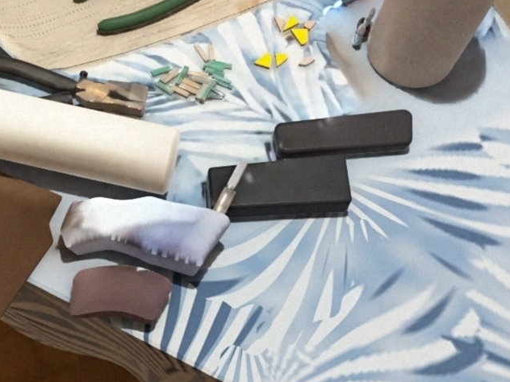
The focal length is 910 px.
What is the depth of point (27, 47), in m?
0.874
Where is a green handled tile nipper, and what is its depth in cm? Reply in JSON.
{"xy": [145, 14], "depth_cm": 88.3}
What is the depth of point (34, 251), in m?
0.787
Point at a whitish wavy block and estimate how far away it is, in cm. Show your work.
Location: (138, 234)
Opposite edges: (65, 216), (215, 244)
Size in pixels = sqrt((215 - 65)^2 + (244 - 216)^2) = 153 px
Actual size: about 13.0 cm
Distance = focal length * actual size / size in pixels = 910 * 13.0 / 153 = 77.3 cm
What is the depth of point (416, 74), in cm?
85.7
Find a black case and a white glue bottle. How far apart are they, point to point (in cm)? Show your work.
Black case: pixel (276, 179), depth: about 80.7 cm
White glue bottle: pixel (85, 130), depth: about 77.6 cm
Gap in the image plane: about 17.0 cm
Depth gap = 80.7 - 77.6 = 3.1 cm
Distance = sqrt(gap in the image plane^2 + depth gap^2) = sqrt(17.0^2 + 3.1^2) = 17.3 cm
